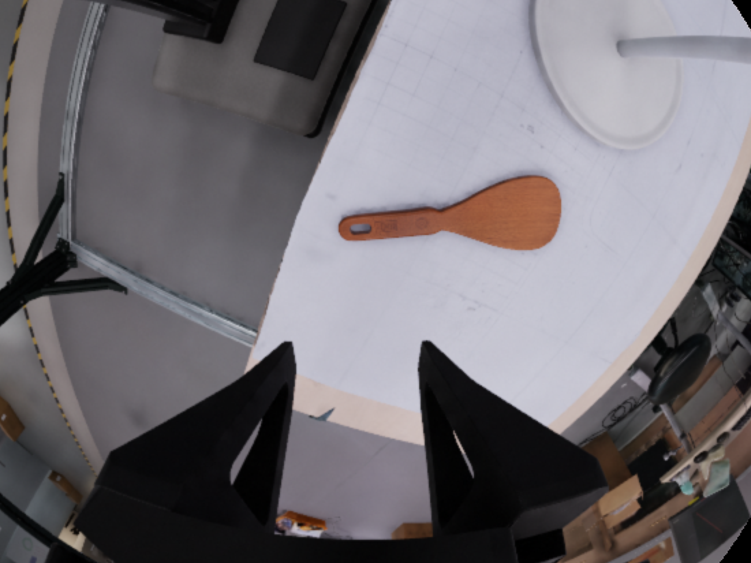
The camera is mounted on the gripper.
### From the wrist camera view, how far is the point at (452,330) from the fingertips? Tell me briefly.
About 275 mm straight-line.

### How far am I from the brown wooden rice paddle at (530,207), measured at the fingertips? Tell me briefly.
255 mm, roughly.

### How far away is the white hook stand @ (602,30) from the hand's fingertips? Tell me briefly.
353 mm from the fingertips.

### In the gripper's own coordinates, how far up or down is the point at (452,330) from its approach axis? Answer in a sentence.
The gripper's vertical error to the point at (452,330), expressed in its own frame, is 149 mm down.

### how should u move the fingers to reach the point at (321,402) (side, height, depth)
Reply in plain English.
47 mm left, 317 mm down and 227 mm forward in the hand's frame.

